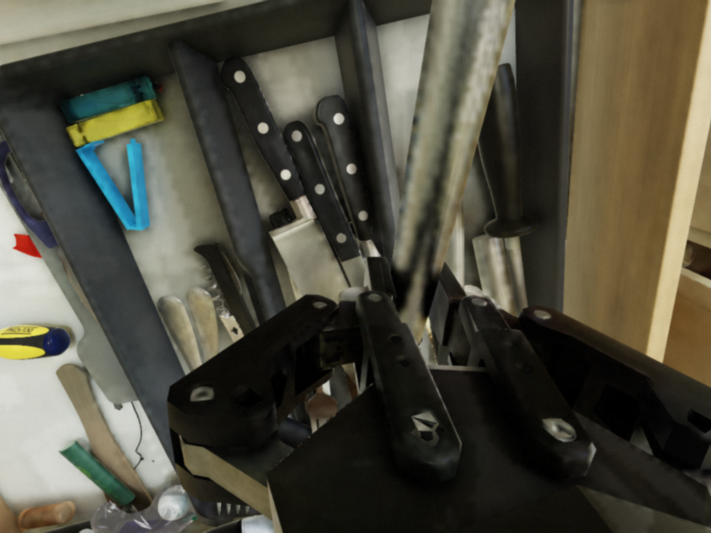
Checking: how far is pixel (388, 284) from my camera right now?
A: 247 mm B: 139 mm
-> B: 139 mm
Report the depth value at the sharpening steel located at (496, 123).
A: 161 mm B: 242 mm
-> B: 242 mm
Give an estimate of the distance between the chef knife located at (302, 263) and the sharpening steel located at (496, 123).
A: 75 mm B: 34 mm C: 355 mm D: 163 mm
-> D: 163 mm
what is distance of the chef knife located at (302, 263) to the camera
A: 140 mm B: 34 mm C: 285 mm D: 69 mm
-> C: 285 mm
How far off is pixel (373, 413) from whoever took this picture?
A: 20 mm B: 40 mm C: 82 mm D: 10 mm
-> C: 82 mm
Estimate the camera's range to pixel (175, 334).
A: 319 mm B: 686 mm
-> A: 319 mm
How far does the camera sit from pixel (662, 466)?
A: 78 mm B: 41 mm
-> A: 78 mm
Pixel (469, 410) is how far from the camera?
A: 25 mm B: 46 mm C: 155 mm D: 84 mm
-> D: 84 mm
